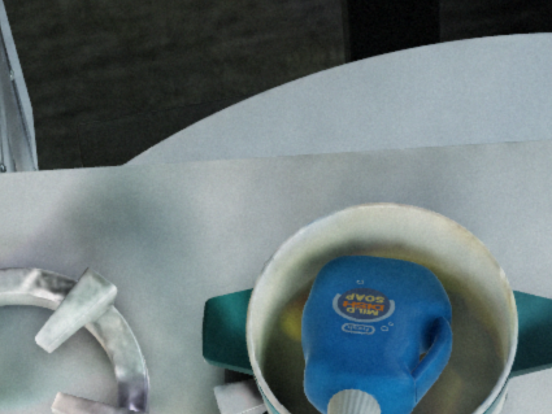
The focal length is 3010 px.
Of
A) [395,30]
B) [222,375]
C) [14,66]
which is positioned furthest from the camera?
[395,30]

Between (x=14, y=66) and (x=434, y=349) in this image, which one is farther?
(x=14, y=66)

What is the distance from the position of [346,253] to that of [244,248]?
7.3 centimetres

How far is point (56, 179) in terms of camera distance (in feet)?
4.933

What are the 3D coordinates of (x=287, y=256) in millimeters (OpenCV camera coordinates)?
(5, 23, 1395)

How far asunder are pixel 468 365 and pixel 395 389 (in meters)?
0.085

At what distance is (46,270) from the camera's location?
1470 millimetres

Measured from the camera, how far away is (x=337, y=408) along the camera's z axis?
133.3cm

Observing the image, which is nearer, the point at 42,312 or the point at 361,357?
the point at 361,357

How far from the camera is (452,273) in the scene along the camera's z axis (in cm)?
142.7

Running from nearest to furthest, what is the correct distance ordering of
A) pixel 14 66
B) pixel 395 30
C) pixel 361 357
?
1. pixel 361 357
2. pixel 14 66
3. pixel 395 30

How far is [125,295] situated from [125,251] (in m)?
0.024

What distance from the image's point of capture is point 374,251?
4.695 ft

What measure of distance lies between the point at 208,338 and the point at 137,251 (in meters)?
0.122

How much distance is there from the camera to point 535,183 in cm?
148.8

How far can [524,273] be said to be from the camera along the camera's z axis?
1.468 metres

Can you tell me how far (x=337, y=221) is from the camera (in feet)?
4.583

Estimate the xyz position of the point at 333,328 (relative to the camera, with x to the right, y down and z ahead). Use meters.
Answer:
(0.026, 0.055, 1.367)

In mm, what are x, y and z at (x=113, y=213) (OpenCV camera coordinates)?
(-81, 3, 1494)

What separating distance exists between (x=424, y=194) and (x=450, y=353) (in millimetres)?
130

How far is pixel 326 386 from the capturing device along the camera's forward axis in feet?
4.418

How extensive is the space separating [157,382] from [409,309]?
14.3cm

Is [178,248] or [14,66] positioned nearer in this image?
[178,248]
